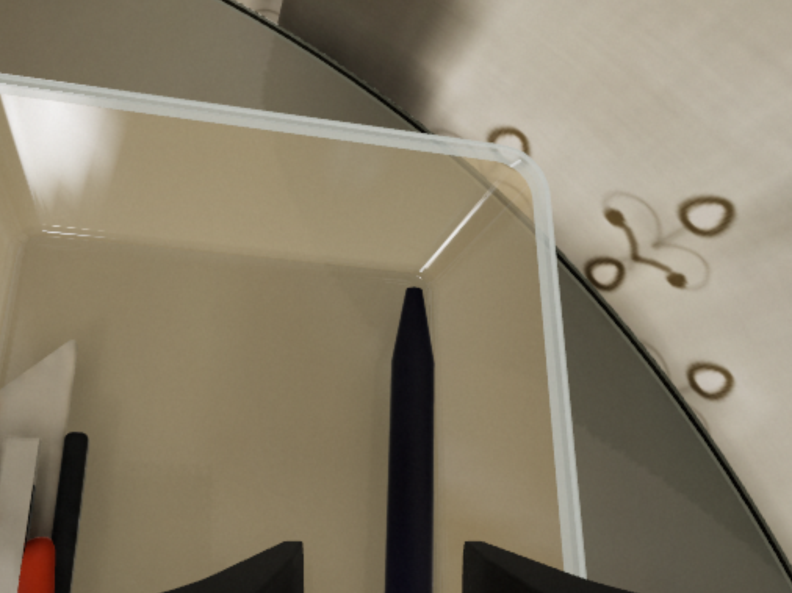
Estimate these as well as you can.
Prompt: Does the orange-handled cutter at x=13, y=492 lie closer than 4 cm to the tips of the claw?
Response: no

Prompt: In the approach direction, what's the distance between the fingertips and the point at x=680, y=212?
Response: 7.6 cm

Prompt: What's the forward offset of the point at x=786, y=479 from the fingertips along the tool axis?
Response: 7.9 cm

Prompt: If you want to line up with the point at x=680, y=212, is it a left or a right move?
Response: right

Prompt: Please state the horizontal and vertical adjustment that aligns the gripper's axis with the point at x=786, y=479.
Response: right: 10.1 cm / down: 1.9 cm

